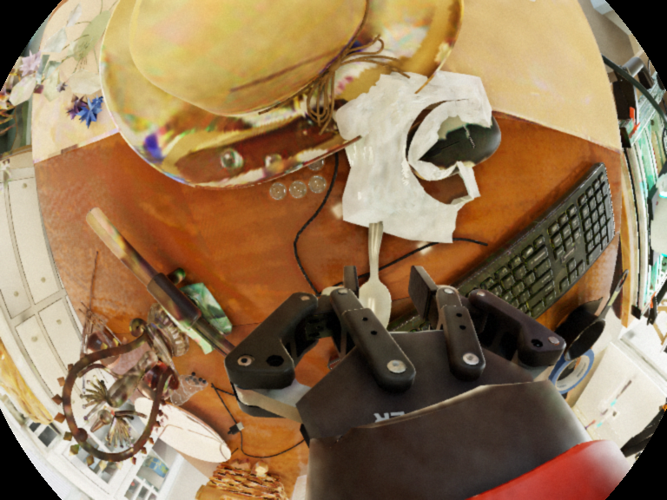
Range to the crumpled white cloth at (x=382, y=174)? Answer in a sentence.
The crumpled white cloth at (x=382, y=174) sits 21.1 cm from the camera.
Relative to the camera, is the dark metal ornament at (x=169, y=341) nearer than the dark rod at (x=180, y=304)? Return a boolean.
false
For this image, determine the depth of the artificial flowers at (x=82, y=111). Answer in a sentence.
The picture puts the artificial flowers at (x=82, y=111) at a depth of 18.6 cm.
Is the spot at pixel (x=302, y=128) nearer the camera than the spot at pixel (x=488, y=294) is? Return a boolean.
false
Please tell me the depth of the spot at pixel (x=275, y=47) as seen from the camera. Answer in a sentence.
The spot at pixel (x=275, y=47) appears at a camera distance of 11.4 cm.
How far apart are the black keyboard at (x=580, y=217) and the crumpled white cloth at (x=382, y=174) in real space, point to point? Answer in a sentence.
The black keyboard at (x=580, y=217) and the crumpled white cloth at (x=382, y=174) are 27.2 cm apart.
